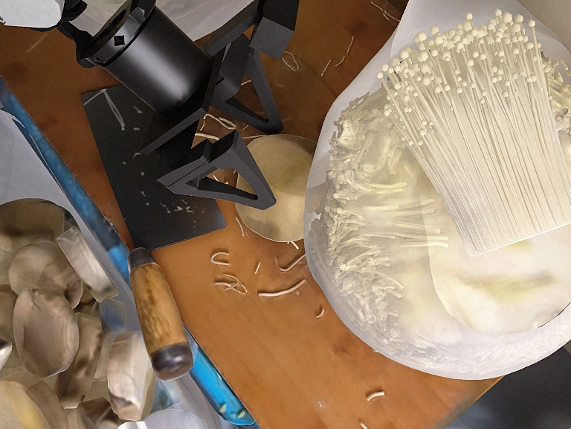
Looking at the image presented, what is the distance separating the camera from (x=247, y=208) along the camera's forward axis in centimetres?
50.2

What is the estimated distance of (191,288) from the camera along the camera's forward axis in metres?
0.49

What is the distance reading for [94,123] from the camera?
1.816 ft

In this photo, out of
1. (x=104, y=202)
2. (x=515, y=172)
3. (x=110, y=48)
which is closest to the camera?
(x=515, y=172)

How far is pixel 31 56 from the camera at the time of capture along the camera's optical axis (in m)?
0.59

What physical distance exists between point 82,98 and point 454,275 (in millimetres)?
380

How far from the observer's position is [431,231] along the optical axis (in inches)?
15.28

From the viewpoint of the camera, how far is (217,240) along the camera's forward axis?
0.51 meters

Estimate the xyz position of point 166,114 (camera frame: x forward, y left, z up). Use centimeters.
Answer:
(44.0, 8.6, 7.3)

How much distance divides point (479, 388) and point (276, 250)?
0.19m

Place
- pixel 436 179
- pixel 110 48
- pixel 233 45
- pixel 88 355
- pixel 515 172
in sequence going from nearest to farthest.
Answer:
pixel 515 172 < pixel 436 179 < pixel 110 48 < pixel 233 45 < pixel 88 355

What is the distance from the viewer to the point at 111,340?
1.902 ft

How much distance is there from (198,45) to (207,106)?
21.5 centimetres

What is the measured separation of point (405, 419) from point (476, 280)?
0.485 ft

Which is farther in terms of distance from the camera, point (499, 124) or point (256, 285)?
point (256, 285)

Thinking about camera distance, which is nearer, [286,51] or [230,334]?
[230,334]

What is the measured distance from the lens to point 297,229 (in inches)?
19.66

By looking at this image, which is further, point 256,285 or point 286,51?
point 286,51

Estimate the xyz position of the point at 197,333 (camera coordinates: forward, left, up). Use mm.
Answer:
(480, 70, -94)

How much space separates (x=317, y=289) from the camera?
0.50 m

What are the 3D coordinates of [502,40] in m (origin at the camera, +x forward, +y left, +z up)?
(0.332, -0.119, 0.095)

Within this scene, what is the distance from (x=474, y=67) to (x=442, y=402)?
0.26m

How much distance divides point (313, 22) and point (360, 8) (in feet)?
0.17
